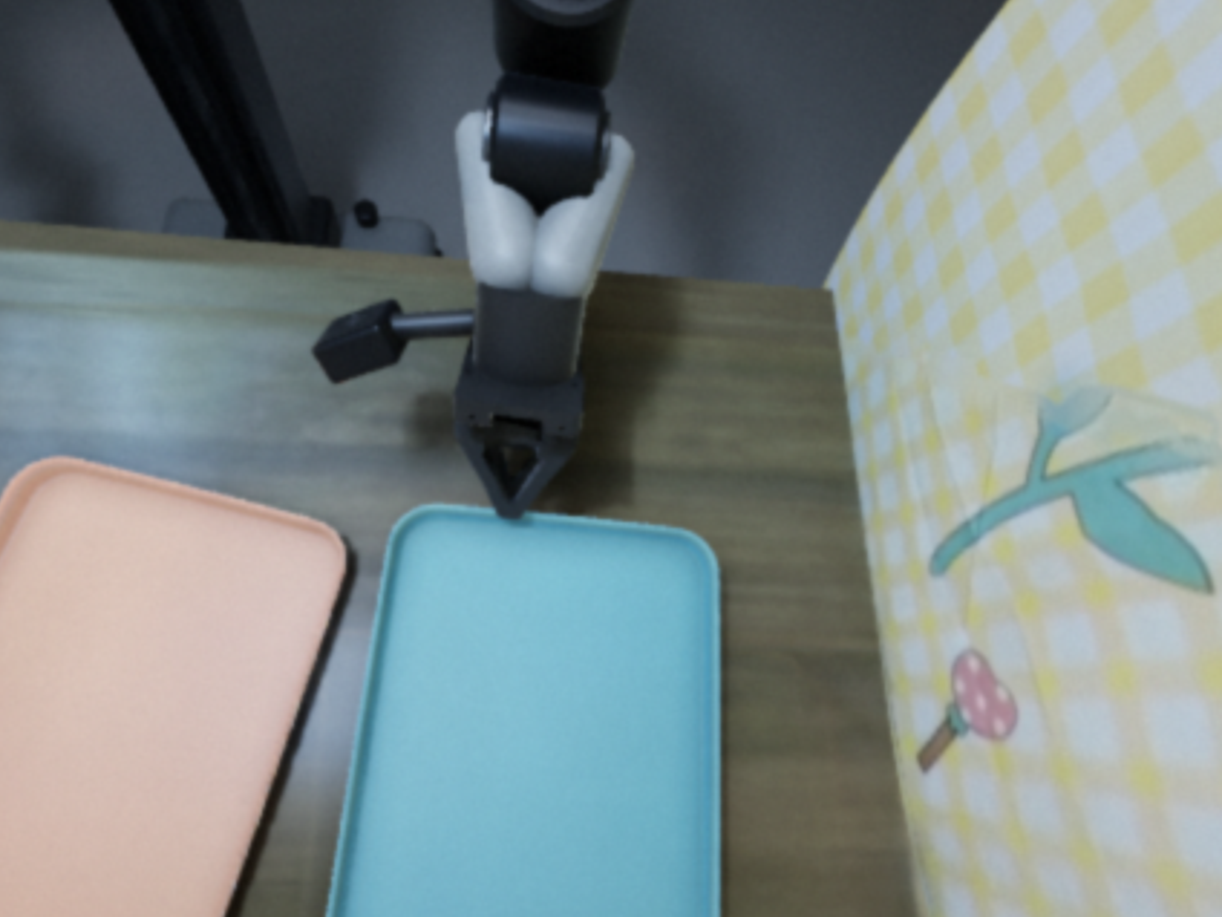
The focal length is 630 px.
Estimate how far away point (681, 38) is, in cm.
163.5
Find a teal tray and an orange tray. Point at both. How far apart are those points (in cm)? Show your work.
Teal tray: at (462, 912), depth ≈ 35.9 cm
Orange tray: at (85, 857), depth ≈ 36.2 cm
Gap in the image plane ≈ 21.8 cm
Depth gap = 36.2 − 35.9 = 0.3 cm
Total distance = √(gap in the image plane² + depth gap²) = √(21.8² + 0.3²) = 21.8 cm
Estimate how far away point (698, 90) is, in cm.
159.2
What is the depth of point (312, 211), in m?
1.04
